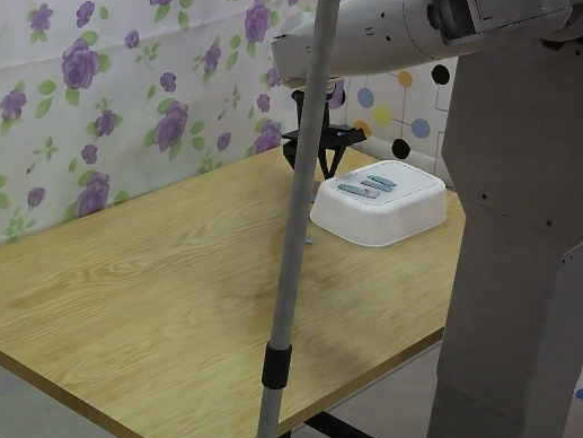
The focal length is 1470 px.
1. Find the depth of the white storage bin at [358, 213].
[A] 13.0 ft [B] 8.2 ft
B
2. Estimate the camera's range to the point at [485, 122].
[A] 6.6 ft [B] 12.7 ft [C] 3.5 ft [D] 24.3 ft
A
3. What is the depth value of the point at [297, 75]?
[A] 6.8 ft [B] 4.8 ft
A
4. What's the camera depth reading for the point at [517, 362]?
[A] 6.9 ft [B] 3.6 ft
A
